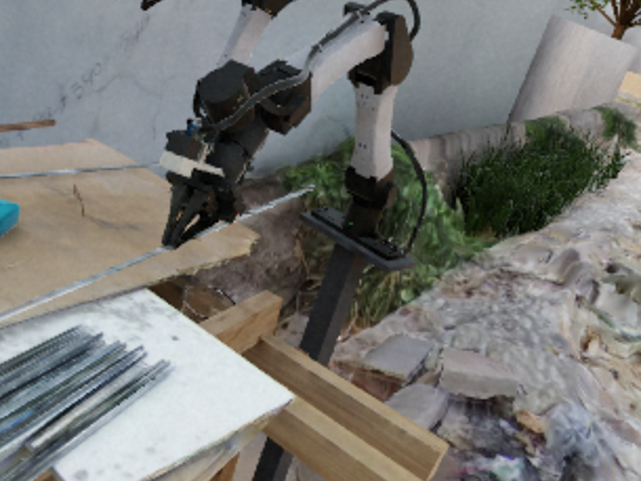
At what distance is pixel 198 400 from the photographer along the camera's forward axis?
70.7 centimetres

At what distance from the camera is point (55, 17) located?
1.804 meters

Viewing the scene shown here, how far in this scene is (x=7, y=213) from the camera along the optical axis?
0.874m

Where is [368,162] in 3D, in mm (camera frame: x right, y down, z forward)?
(78, -138, 1184)

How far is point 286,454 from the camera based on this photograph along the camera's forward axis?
4.844 feet

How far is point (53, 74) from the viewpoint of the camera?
74.20 inches

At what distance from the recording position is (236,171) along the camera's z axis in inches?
32.42

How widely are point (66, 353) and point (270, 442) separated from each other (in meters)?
0.871

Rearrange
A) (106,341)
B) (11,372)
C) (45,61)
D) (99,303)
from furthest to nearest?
(45,61), (99,303), (106,341), (11,372)

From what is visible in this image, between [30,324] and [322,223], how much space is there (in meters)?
0.675

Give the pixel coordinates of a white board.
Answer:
[133,446]

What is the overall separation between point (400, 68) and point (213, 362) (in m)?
0.548

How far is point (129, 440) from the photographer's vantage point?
62.0 cm

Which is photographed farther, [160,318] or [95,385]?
[160,318]

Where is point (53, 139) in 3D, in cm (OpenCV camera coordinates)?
(-85.8, -32.3, 199.5)

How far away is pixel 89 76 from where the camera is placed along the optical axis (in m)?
2.013

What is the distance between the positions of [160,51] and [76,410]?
185.4cm
